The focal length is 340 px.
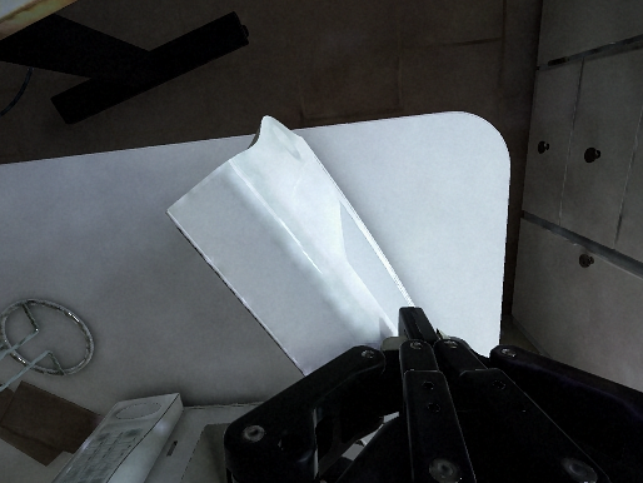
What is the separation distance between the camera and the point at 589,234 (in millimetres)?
793

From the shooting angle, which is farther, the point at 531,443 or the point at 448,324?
the point at 448,324

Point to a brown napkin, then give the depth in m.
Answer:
(31, 406), 0.562 m

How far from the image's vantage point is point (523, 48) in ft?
3.336

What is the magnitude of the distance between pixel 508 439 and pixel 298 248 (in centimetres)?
8.9

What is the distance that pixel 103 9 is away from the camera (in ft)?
3.441

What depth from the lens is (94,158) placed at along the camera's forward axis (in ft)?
1.424

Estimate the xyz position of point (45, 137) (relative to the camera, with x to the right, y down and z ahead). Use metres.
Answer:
(-0.891, -0.337, 1.175)

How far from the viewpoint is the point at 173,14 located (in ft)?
3.421

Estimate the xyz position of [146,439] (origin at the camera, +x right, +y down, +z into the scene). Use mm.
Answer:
(-230, 265, 454)

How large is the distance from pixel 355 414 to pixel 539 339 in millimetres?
1208

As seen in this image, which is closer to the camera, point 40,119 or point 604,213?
point 604,213

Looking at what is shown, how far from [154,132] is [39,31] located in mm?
581

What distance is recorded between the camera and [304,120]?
3.666 ft

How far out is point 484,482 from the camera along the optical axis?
0.066m

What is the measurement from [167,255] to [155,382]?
0.223m

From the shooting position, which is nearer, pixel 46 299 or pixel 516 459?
pixel 516 459

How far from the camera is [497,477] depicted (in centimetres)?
6.7
